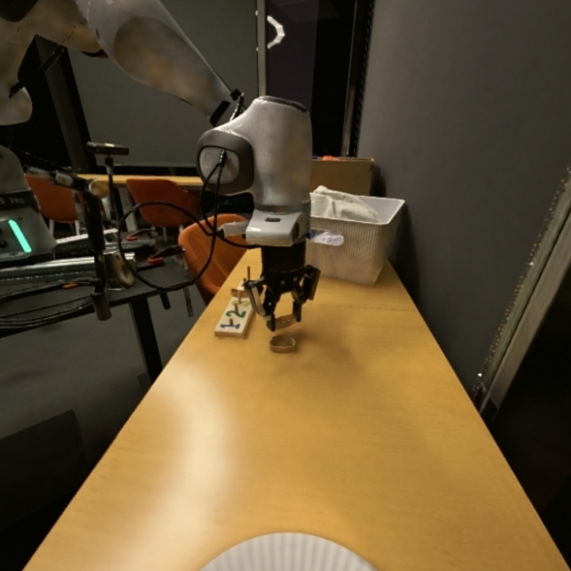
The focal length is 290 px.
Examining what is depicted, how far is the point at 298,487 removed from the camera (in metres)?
0.297

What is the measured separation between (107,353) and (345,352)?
62.72 inches

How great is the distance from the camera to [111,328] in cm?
182.1

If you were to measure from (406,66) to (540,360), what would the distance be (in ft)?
3.590

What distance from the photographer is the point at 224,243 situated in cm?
123.8

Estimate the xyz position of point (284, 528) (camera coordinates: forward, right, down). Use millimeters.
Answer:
(264, -1, 228)

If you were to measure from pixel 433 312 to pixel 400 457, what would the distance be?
409mm

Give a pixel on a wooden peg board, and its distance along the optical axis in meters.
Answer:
(241, 316), 0.569 meters

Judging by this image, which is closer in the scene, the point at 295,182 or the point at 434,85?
the point at 295,182

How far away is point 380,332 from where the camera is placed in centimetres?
55.3

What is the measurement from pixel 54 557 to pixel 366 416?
342mm

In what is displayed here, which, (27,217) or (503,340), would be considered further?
(27,217)

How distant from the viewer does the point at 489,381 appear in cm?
43.5

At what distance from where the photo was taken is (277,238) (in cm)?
37.6

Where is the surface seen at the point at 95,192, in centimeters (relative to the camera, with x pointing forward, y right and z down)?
(50.8, -33.9, -16.6)

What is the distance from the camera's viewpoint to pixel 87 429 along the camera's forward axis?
3.828 ft

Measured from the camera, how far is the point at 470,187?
0.538 metres

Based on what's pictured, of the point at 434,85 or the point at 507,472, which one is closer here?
the point at 507,472
